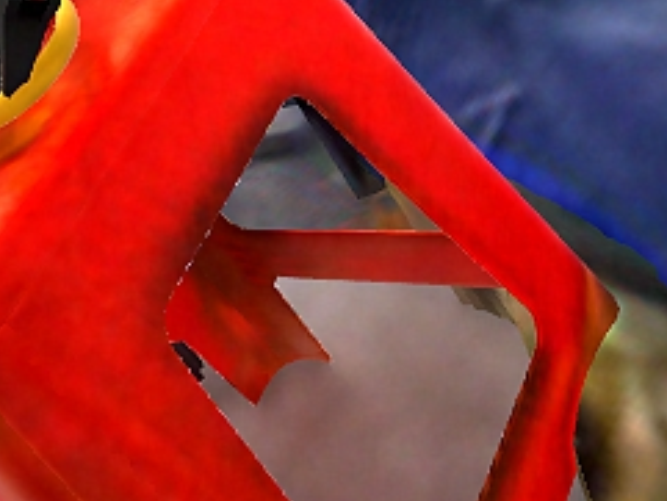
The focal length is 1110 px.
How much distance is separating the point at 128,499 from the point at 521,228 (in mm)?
282

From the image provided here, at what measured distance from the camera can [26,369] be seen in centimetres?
37.3

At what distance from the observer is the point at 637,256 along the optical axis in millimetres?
706

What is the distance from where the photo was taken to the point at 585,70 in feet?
2.61

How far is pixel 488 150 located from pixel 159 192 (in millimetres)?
451

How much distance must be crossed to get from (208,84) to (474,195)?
17.8 cm

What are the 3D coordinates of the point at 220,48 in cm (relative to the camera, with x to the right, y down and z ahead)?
(-4.7, -8.4, 45.8)

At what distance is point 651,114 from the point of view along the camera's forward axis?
2.440 feet

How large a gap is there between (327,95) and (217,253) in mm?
352

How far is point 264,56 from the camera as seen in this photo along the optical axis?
0.48 meters

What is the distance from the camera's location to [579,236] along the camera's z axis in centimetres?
72.4

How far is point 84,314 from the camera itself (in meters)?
0.39

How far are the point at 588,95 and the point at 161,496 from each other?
0.48 m

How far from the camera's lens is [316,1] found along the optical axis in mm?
508

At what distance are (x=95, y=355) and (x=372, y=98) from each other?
0.20 metres

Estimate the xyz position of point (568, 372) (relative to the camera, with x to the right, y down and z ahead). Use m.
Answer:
(0.121, 0.063, 0.616)

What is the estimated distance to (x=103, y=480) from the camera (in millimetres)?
396

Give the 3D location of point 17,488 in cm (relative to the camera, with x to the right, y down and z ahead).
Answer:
(-11.4, 8.6, 39.3)
